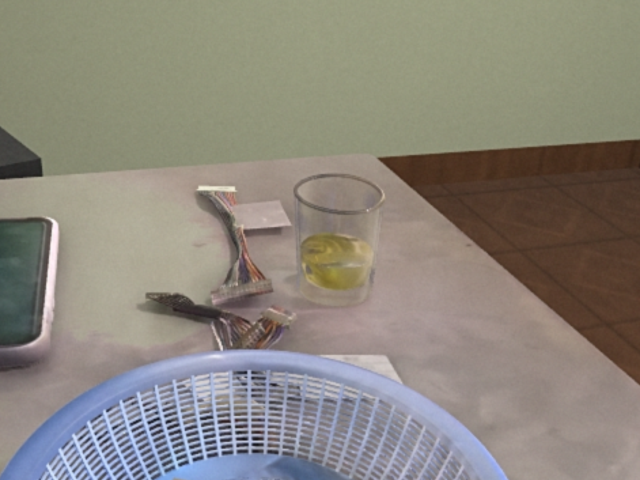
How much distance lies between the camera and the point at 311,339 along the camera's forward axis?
1.502 feet

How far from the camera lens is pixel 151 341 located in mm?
444

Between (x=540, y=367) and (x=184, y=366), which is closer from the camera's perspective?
(x=184, y=366)

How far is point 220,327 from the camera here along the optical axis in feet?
1.52

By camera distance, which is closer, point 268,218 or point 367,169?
point 268,218

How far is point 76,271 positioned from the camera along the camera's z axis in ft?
1.66

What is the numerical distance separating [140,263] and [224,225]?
0.262 ft

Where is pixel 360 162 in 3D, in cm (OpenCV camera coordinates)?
(3.6, -6.9, 71.0)

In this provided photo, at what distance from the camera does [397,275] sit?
53.2 centimetres

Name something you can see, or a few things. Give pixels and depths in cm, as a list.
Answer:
- clear glass [341,218]: 45.6 cm
- wire harness [175,297]: 46.9 cm

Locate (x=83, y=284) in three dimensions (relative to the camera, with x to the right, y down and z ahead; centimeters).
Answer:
(-14.6, 2.8, 49.3)

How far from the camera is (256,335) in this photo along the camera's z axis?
42.2 centimetres

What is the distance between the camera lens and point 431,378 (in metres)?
0.43

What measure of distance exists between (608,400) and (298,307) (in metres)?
0.18

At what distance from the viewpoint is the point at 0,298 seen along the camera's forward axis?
0.45 m

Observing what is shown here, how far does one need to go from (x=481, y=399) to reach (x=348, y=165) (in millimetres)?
325

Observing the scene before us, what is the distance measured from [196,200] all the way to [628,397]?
1.119 ft

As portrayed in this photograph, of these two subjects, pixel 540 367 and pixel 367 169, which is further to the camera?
pixel 367 169
